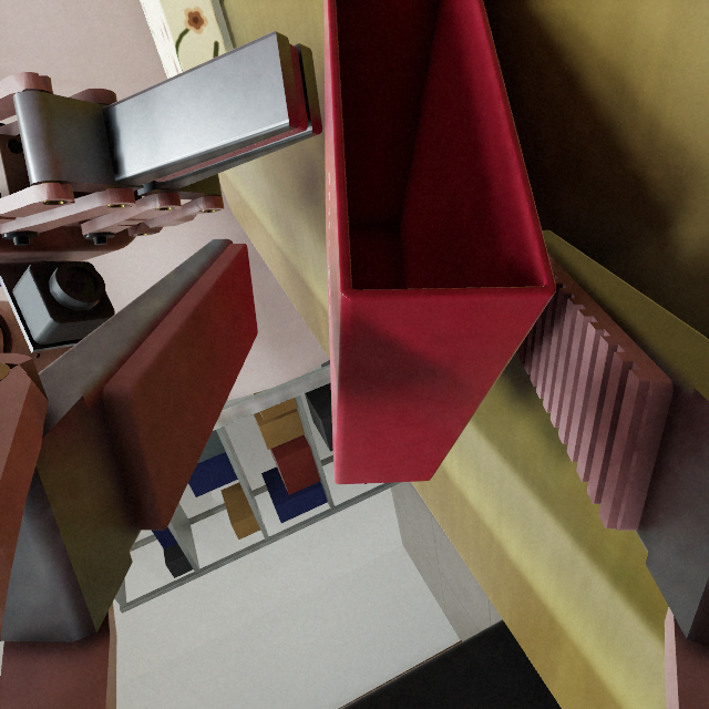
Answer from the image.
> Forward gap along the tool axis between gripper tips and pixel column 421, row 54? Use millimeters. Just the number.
32
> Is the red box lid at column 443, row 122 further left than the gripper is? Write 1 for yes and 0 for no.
0
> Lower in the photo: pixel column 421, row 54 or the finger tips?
the finger tips
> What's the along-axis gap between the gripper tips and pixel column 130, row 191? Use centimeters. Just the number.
5.5
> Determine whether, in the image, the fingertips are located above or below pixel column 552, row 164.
below
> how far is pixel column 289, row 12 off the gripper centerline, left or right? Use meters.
left: 0.033
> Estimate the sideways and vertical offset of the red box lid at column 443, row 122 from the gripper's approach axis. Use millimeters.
right: 12; up: 29
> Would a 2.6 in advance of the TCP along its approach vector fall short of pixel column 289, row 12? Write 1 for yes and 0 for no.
1
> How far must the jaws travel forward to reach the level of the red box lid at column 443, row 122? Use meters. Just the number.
0.013
